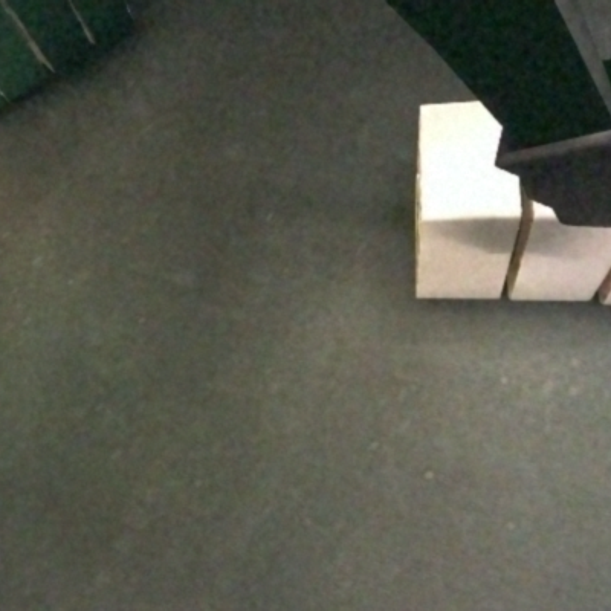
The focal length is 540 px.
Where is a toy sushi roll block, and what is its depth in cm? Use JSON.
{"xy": [454, 222], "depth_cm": 11.6}
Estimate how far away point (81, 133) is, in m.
0.21
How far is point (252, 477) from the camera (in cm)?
13.2
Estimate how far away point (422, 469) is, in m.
0.12
